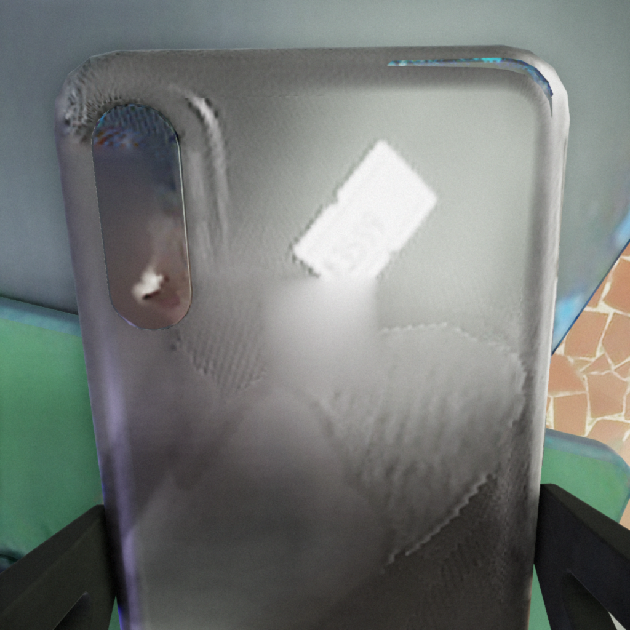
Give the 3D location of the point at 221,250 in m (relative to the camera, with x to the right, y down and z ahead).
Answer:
(-0.014, -0.010, 0.089)

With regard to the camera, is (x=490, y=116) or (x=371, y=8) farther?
(x=371, y=8)

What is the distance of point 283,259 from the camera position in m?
0.089

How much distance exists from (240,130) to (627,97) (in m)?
0.089

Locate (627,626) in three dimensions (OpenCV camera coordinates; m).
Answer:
(0.041, 0.040, 0.077)

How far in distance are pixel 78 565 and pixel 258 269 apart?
5.4 cm

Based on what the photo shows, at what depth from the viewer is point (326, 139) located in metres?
0.085

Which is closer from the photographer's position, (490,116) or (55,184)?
(490,116)

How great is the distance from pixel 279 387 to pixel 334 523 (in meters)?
0.026

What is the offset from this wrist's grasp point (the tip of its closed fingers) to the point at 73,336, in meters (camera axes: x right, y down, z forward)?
(-0.053, -0.033, 0.015)

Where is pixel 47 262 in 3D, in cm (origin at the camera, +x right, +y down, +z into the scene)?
(-5.9, -1.2, 13.1)

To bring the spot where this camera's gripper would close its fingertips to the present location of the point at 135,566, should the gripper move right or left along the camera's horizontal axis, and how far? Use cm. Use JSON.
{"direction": "left", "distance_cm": 3.3}

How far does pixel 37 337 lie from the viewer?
0.125m

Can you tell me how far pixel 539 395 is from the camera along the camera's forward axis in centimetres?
9.7

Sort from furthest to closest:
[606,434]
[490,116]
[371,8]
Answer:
1. [606,434]
2. [371,8]
3. [490,116]

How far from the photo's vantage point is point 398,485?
0.327 ft

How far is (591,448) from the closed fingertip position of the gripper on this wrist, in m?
0.068

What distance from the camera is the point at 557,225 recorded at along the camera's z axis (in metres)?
0.090

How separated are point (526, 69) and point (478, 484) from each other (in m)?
0.065

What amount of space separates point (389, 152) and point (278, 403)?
0.138 feet

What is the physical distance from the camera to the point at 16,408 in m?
0.129

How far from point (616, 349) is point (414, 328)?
40.06 inches

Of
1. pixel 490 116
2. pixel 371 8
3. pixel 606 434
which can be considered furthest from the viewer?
pixel 606 434

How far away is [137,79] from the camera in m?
0.082

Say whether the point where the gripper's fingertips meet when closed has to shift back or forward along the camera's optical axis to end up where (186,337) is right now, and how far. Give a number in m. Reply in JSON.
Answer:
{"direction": "back", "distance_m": 0.019}

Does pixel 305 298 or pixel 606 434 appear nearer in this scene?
pixel 305 298

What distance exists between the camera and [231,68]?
8.2 cm
